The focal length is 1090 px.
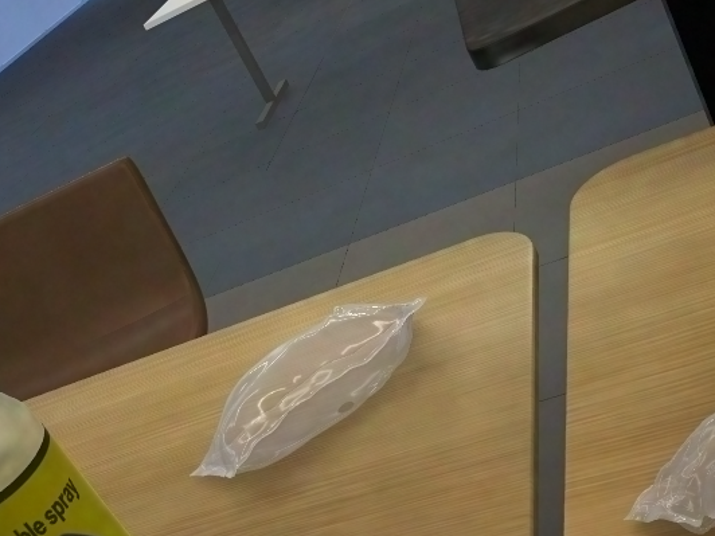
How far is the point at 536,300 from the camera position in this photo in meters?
0.729

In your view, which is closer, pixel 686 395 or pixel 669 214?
pixel 686 395

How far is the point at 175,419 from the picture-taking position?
2.674 ft

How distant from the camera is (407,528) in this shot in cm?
57.9

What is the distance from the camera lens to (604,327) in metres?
0.652

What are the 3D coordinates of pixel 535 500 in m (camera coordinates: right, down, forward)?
(0.091, 0.119, 0.560)

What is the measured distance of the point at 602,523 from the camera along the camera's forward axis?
515 millimetres

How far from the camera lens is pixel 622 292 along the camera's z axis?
674 millimetres

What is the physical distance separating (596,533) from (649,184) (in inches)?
13.17

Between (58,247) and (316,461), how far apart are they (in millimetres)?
1150

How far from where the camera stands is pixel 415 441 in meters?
0.645

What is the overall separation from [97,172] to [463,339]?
1091mm

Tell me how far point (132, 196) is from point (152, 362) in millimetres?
780

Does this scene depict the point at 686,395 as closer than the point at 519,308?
Yes

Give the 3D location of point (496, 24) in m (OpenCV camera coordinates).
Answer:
(0.106, -0.186, 0.833)

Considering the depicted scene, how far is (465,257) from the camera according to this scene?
81.9 cm

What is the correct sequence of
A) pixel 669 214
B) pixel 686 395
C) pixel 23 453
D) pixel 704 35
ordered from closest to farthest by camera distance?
pixel 23 453
pixel 686 395
pixel 669 214
pixel 704 35

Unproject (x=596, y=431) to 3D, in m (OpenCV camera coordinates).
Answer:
(0.125, 0.086, 0.574)

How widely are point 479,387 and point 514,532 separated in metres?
0.136

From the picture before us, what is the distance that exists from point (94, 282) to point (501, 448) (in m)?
1.224

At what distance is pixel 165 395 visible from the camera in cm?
85.9

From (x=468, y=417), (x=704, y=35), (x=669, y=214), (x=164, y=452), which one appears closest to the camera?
(x=468, y=417)
